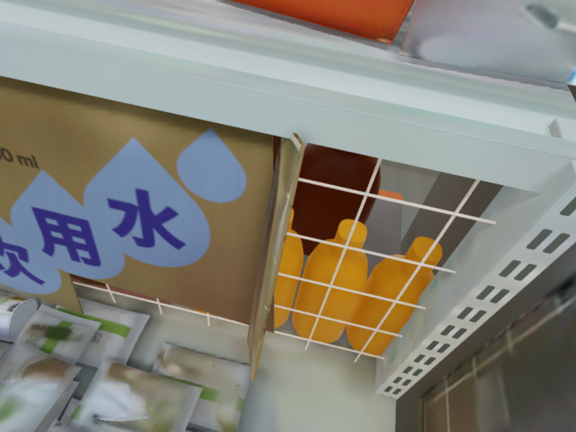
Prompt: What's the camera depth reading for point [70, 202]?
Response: I'd estimate 0.344m.

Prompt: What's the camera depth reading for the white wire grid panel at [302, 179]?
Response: I'd estimate 0.290m.

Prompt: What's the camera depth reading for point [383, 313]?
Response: I'd estimate 0.431m.

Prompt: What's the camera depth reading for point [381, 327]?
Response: I'd estimate 0.451m.

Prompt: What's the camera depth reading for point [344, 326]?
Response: I'd estimate 0.490m.

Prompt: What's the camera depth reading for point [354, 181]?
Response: I'd estimate 0.494m.

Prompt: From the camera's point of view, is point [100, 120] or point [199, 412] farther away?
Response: Looks like point [199, 412].

